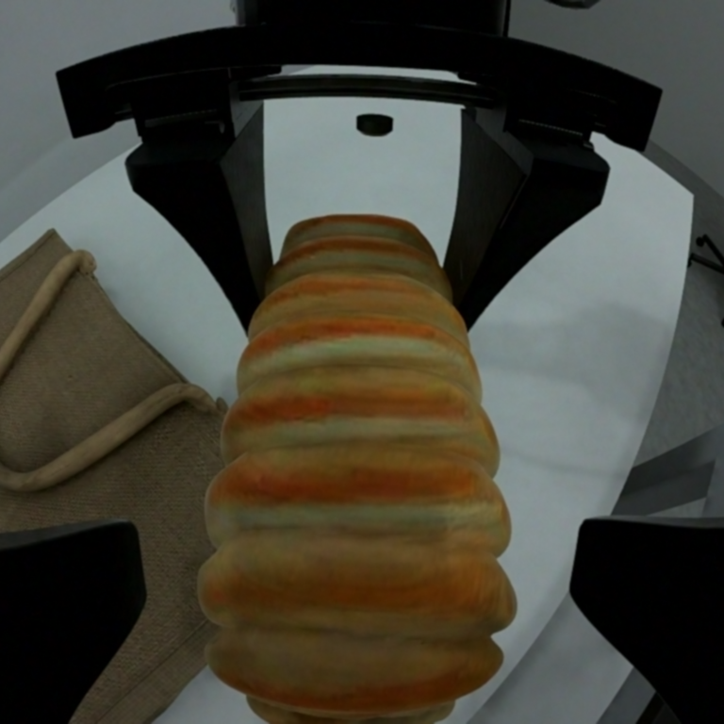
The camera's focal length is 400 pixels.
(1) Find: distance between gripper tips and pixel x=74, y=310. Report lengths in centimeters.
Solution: 28 cm.
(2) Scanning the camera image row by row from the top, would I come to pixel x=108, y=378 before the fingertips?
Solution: Yes.
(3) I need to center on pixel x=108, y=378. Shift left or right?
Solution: Left.
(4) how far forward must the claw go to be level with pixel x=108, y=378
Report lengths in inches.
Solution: 6 in.
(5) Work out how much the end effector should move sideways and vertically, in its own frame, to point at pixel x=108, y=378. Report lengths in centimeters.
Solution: Left: 16 cm, then up: 4 cm.
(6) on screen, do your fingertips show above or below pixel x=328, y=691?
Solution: Above.
